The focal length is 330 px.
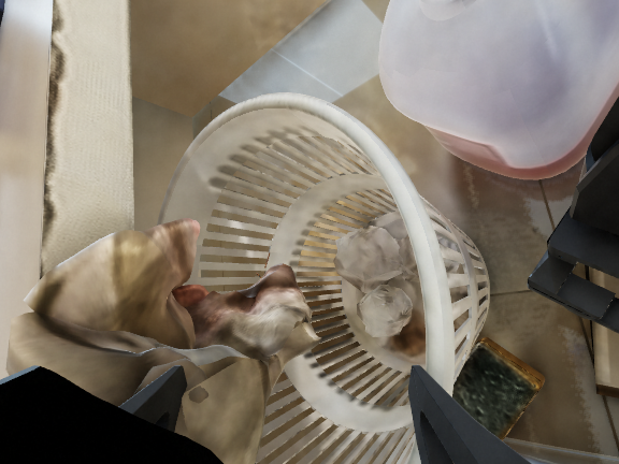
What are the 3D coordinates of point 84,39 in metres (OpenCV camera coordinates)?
(-0.119, -0.103, 0.180)

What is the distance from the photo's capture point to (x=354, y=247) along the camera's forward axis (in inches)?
15.65

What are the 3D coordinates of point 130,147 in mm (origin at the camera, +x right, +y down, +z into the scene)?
(-97, -46, 184)

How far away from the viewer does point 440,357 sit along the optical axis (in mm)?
125

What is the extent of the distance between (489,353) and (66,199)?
0.384 metres

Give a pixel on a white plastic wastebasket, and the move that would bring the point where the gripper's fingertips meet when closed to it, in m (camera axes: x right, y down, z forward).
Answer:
(211,172), offset (-0.083, -0.108, 0.176)

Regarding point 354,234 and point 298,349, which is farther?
point 354,234

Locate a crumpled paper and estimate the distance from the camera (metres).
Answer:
[397,306], 0.388 metres

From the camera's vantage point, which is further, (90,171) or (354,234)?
(354,234)

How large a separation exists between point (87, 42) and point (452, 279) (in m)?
0.239

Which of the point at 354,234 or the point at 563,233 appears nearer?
the point at 563,233

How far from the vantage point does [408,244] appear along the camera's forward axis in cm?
38.8

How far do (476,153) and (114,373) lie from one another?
33.1 centimetres

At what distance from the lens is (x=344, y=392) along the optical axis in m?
0.357

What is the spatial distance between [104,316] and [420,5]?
247 mm

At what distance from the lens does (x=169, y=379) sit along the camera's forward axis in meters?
0.112

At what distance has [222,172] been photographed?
0.993 feet

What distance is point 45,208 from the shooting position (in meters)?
0.150

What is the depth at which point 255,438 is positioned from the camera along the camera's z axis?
0.448 ft
